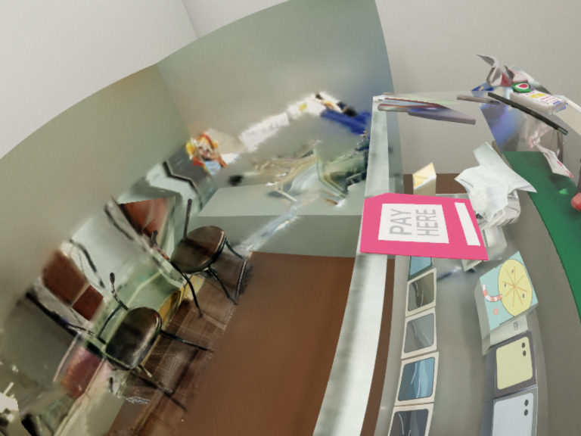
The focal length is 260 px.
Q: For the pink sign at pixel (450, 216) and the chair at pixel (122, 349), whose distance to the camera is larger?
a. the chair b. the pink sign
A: a.
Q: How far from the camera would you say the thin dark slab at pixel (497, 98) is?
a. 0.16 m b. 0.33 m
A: b.
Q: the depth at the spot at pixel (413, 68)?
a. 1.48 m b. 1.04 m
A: a.
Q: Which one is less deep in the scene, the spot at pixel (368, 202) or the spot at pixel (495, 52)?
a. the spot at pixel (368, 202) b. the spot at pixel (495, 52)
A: a.
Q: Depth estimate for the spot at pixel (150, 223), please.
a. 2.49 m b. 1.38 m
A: b.
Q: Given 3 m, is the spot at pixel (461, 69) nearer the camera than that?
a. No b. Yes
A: b.
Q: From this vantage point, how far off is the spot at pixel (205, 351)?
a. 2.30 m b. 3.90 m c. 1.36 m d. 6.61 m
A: c.
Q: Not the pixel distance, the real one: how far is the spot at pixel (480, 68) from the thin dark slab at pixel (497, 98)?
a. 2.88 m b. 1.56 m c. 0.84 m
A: b.
